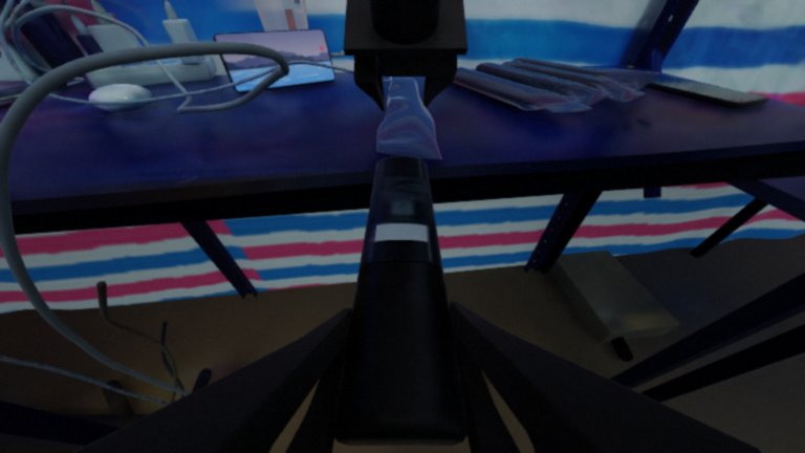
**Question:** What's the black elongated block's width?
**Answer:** 38 millimetres.

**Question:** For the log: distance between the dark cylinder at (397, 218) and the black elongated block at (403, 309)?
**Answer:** 54 millimetres.

